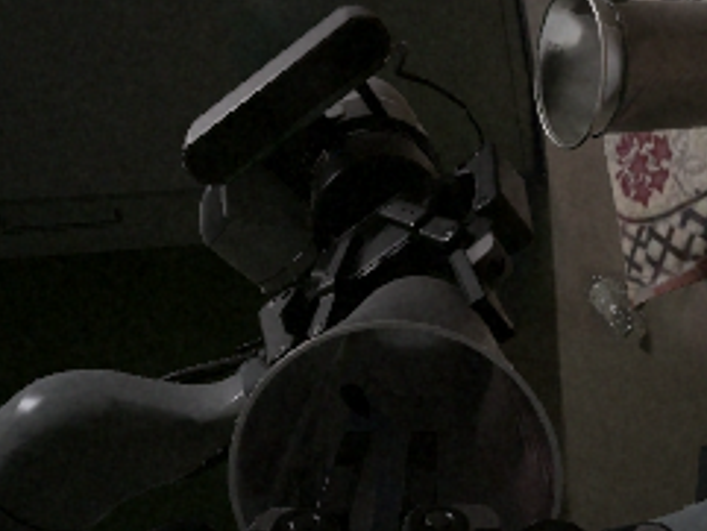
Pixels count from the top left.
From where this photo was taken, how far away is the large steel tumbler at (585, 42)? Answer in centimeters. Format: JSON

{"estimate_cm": 49.1}

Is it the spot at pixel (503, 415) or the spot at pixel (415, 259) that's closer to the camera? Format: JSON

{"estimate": "spot at pixel (503, 415)"}

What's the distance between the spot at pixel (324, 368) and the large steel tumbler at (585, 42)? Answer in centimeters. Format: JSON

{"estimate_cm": 39.9}

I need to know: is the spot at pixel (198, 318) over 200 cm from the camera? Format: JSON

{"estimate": false}

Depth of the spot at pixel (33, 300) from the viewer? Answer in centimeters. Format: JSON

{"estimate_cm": 171.8}

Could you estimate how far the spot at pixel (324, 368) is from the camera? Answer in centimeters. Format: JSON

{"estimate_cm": 21.4}

